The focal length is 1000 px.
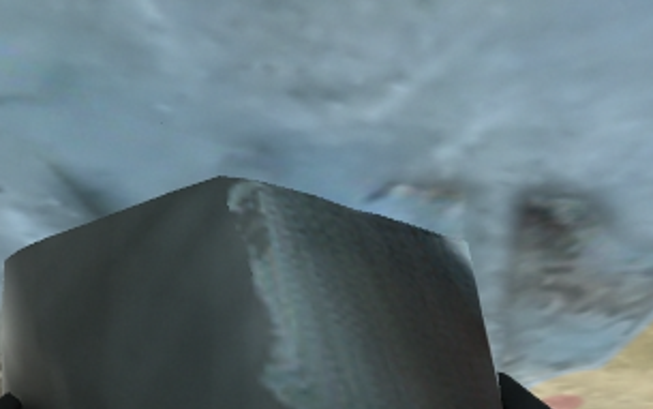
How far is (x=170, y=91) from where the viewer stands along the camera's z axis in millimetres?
148

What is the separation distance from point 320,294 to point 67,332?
0.087 ft

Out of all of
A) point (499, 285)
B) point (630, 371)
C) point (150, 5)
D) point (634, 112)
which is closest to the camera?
point (150, 5)

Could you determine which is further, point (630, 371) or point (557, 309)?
point (630, 371)

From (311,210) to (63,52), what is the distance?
0.182ft

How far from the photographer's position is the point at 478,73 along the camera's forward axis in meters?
0.15

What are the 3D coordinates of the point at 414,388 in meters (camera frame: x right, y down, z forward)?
(0.008, 0.017, 0.094)

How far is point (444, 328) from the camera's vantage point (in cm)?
10.2

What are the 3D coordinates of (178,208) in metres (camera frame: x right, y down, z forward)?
(-0.015, 0.000, 0.102)

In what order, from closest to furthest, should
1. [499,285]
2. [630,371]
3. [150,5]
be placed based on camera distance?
[150,5] → [499,285] → [630,371]

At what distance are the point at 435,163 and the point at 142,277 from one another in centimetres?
7.7

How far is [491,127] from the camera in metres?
0.16

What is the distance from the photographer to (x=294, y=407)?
0.285 feet

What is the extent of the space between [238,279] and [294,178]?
7.5 cm

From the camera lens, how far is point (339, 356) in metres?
0.09

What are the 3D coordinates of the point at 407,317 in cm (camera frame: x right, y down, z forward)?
(0.8, 1.1, 10.0)

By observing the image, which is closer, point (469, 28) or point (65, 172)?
point (469, 28)

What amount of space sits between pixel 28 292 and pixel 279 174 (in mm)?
66

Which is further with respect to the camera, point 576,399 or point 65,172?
point 576,399

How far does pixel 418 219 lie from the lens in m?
0.18

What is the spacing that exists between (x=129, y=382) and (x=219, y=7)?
0.193 feet

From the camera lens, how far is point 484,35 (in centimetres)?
14.0

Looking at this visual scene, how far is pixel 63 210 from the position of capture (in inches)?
6.87
